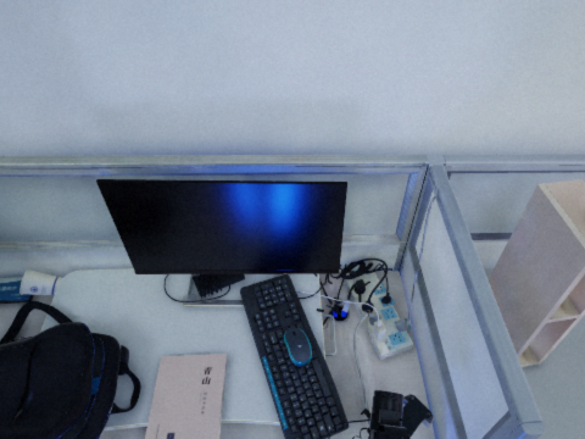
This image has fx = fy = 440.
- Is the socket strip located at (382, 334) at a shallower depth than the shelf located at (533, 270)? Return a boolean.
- false
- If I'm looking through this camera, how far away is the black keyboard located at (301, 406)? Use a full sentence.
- The distance from the camera to the black keyboard located at (301, 406) comes out to 104.5cm.
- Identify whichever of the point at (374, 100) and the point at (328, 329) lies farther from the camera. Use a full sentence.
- Comparing how far the point at (374, 100) and the point at (328, 329) are from the camera, the farther is the point at (328, 329).
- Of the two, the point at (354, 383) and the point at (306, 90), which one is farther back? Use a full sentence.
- Seen from the camera, of the point at (354, 383) and the point at (306, 90) the further one is the point at (354, 383).
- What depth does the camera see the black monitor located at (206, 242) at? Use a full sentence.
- From the viewpoint of this photo, the black monitor located at (206, 242) is 113.5cm away.
